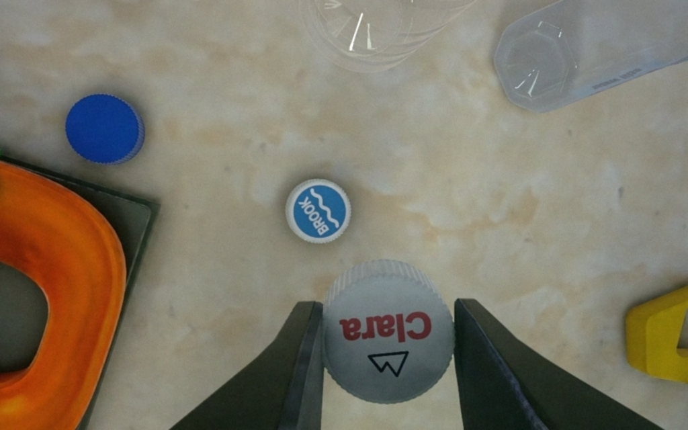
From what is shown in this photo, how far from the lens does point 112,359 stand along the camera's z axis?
239 millimetres

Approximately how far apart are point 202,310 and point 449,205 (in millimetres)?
133

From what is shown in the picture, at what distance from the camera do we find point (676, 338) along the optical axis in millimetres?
272

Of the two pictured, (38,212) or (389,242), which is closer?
(38,212)

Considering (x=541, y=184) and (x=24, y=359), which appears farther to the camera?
(x=541, y=184)

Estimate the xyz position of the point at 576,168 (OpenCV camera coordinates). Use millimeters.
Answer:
(124, -25, 276)

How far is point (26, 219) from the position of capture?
0.21 metres

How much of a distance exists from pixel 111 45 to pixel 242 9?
2.41 inches

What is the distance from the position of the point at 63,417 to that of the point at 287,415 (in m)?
0.19

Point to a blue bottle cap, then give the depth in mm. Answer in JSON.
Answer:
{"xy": [96, 115], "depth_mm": 221}

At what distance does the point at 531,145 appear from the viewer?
0.27 metres

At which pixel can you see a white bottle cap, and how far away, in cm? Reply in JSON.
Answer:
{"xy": [374, 355], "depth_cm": 11.2}

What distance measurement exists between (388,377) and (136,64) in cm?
19.1

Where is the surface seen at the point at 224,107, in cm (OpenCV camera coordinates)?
(-5.6, -5.0, 24.2)

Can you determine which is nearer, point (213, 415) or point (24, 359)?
point (213, 415)

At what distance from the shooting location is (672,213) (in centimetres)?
28.8

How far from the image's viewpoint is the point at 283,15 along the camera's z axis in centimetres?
24.4

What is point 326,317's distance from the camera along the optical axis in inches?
4.37

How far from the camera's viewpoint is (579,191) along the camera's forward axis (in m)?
0.28
